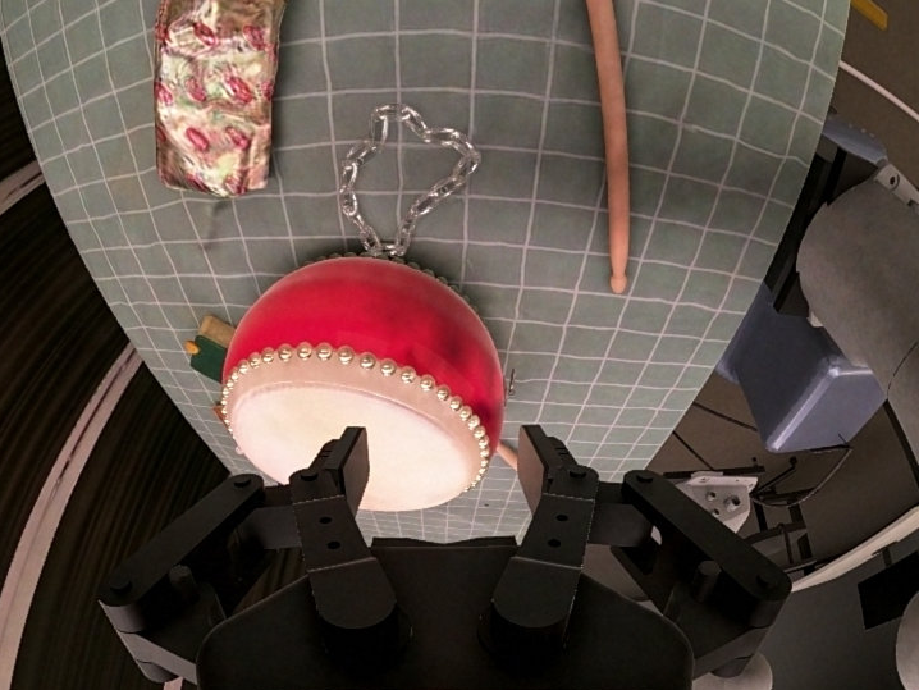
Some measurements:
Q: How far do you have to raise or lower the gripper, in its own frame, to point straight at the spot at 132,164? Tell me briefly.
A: You'd move 17.5 cm up.
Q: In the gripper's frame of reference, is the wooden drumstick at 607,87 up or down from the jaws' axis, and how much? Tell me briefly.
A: Shift 18.2 cm up.
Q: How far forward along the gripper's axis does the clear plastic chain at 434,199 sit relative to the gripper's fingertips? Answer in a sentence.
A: In the pointing direction, the distance still to close between the jaws and the clear plastic chain at 434,199 is 15.4 cm.
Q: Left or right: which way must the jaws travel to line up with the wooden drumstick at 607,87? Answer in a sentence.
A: With the gripper as reference, the wooden drumstick at 607,87 sits to the right.
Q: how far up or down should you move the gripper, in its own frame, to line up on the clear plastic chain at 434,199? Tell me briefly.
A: Go 11.6 cm up.
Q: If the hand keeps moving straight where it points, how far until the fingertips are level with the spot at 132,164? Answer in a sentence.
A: The spot at 132,164 lies ahead of the gripper tips, along the gripper axis, by 15.4 cm.
